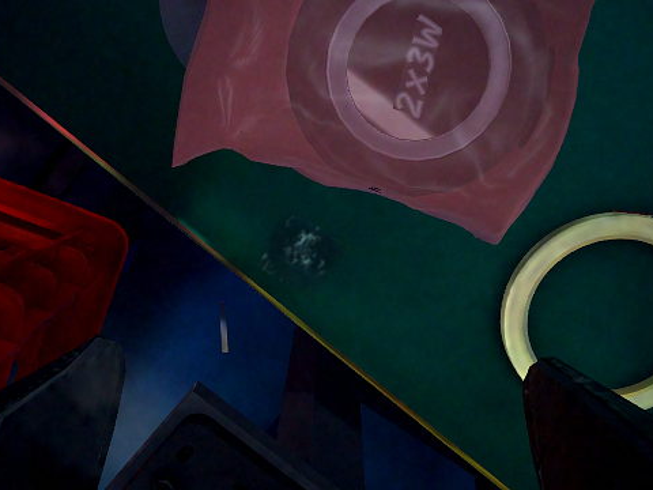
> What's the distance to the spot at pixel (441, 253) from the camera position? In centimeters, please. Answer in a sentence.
The camera sees the spot at pixel (441, 253) at a depth of 32.7 centimetres.
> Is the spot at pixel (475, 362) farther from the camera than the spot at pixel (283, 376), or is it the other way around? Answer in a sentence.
Comparing the spot at pixel (283, 376) and the spot at pixel (475, 362), the more distant object is the spot at pixel (283, 376).
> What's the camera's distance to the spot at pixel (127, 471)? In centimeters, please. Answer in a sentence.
From the viewpoint of this photo, the spot at pixel (127, 471) is 33.8 centimetres away.
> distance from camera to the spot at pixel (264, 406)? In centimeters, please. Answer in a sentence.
From the lens, the spot at pixel (264, 406) is about 117.2 centimetres away.
